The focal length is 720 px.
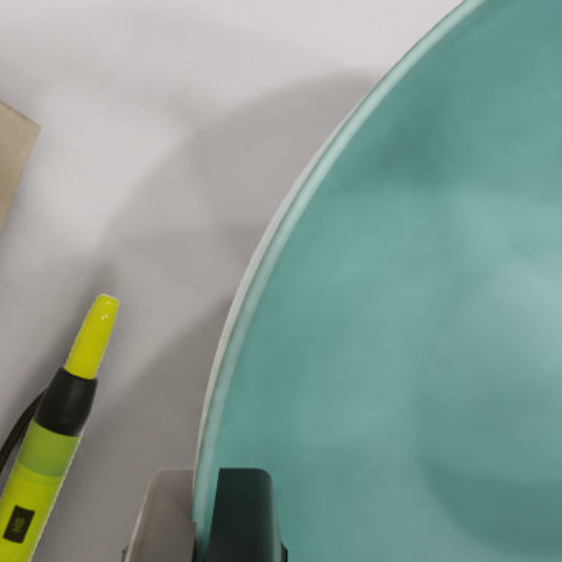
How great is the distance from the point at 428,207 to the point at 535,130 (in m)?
0.026

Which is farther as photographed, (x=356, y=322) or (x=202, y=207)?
(x=202, y=207)

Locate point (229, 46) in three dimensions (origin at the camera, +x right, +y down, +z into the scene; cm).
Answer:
(-1.3, -6.0, 18.3)

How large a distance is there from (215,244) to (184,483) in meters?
0.103

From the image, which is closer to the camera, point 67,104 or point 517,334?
point 517,334

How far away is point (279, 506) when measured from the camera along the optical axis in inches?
5.29

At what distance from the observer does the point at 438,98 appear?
12.5cm

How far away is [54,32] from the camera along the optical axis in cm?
17.4

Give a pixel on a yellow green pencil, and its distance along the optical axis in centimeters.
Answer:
(23,523), 17.2 centimeters

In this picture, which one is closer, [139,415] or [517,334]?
[517,334]

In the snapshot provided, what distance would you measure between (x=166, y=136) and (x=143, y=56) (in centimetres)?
2.1

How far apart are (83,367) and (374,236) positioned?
8.0 centimetres

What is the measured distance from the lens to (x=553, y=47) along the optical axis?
0.419 ft

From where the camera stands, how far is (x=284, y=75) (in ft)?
0.612

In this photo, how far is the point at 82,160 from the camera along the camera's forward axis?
0.587ft

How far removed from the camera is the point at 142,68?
0.179 meters

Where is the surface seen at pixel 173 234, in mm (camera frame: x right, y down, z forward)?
(-28, -12, 185)

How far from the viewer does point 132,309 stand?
0.607 ft
